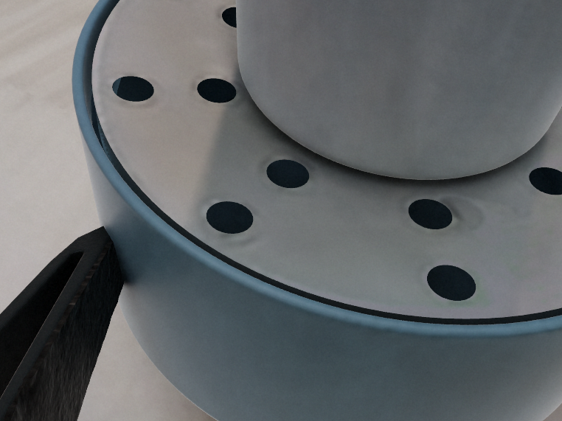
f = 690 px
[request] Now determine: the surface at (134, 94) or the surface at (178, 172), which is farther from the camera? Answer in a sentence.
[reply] Between the surface at (134, 94) and the surface at (178, 172), the one lying at greater depth is the surface at (134, 94).
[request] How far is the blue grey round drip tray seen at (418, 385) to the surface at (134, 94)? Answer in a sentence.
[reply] The direct distance between the blue grey round drip tray seen at (418, 385) and the surface at (134, 94) works out to 3.7 in.
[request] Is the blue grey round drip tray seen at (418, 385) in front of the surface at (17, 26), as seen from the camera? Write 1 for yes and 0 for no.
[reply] 1
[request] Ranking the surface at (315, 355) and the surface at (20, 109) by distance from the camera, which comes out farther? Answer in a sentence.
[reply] Ranking the surface at (315, 355) and the surface at (20, 109) by depth, the farther comes out as the surface at (20, 109).
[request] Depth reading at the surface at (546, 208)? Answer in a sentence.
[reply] In camera coordinates, the surface at (546, 208) has a depth of 4.4 in.
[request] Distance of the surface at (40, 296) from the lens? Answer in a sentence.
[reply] Seen from the camera, the surface at (40, 296) lies at a depth of 4.2 in.
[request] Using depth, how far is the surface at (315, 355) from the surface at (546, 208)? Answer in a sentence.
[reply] From the surface at (315, 355) to the surface at (546, 208) it is 1.8 in.
